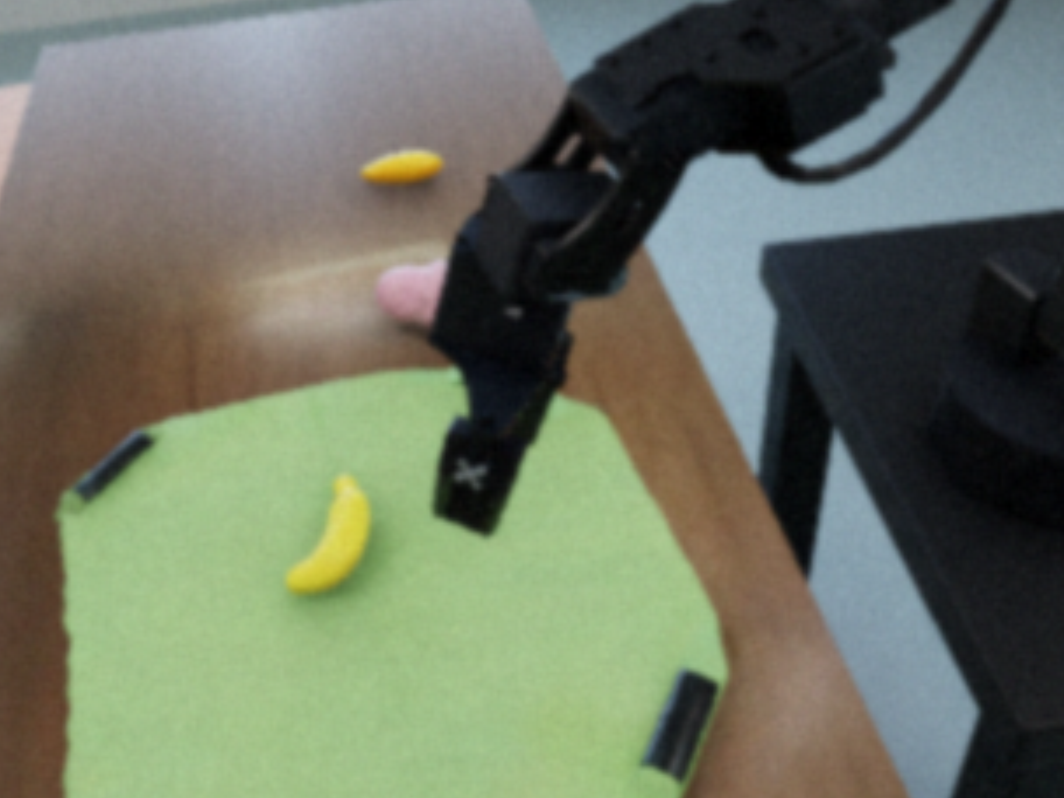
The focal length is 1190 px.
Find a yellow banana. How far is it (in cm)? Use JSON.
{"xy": [313, 572], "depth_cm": 57.6}
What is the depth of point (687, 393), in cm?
67.5
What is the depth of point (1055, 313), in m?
0.549
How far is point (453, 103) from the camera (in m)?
0.966
